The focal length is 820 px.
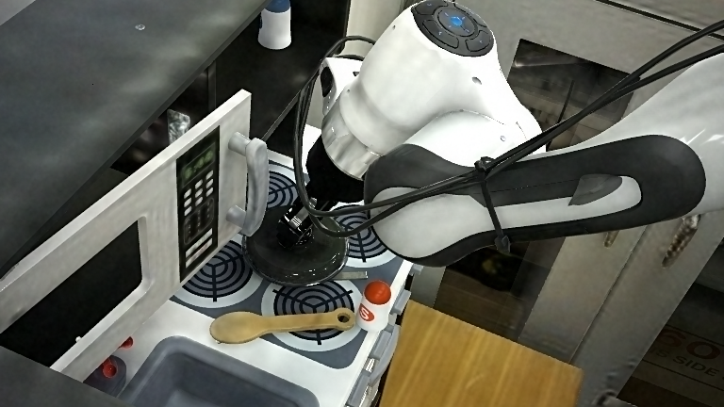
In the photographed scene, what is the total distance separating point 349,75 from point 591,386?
1.207 meters

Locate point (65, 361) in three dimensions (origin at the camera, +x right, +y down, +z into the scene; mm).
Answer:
(-202, 108, 560)

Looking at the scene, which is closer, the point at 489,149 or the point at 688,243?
the point at 489,149

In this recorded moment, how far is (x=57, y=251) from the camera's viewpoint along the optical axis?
1.597ft

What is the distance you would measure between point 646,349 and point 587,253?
0.864 ft

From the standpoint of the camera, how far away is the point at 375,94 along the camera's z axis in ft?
2.245

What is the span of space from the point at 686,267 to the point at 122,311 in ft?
3.733

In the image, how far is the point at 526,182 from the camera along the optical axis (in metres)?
0.557

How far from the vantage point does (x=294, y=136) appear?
76.6cm

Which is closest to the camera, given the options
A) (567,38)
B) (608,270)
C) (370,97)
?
(370,97)

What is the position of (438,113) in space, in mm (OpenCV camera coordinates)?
(64, -75, 684)

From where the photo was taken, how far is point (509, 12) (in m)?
1.258

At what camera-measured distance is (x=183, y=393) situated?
0.899m

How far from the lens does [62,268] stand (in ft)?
1.640

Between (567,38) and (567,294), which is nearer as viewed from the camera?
(567,38)

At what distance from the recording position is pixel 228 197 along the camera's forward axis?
65.8 cm

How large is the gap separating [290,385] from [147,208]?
1.149 ft
